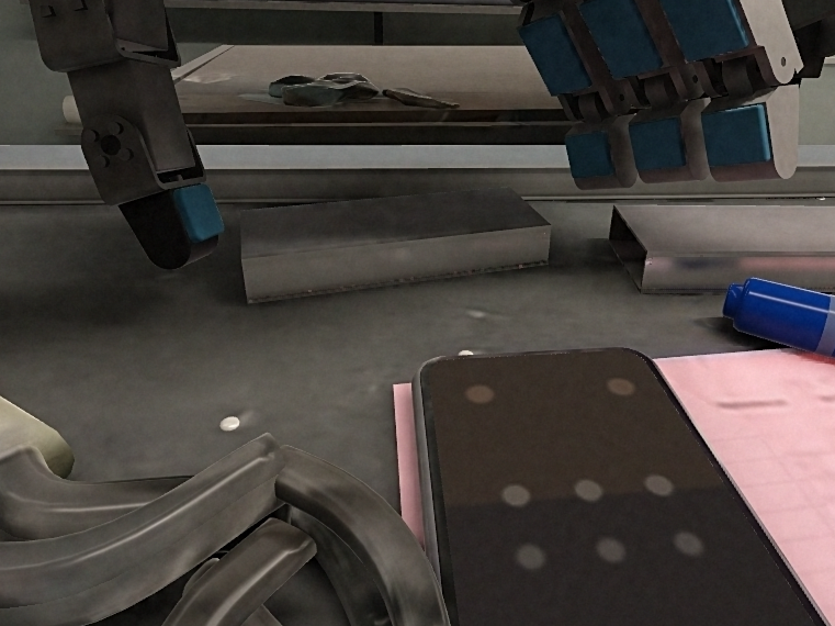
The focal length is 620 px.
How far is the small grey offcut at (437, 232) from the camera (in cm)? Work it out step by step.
Actual size ≈ 12.3 cm
Edge pixels: (241, 257), (545, 219)
Size in pixels = √((545 - 241)² + (257 - 219)²) = 306 px
Depth = focal length × actual size / size in pixels = 620 × 12.3 / 306 = 24.9 cm
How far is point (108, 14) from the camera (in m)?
0.181
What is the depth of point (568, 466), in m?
0.148
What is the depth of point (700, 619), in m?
0.115
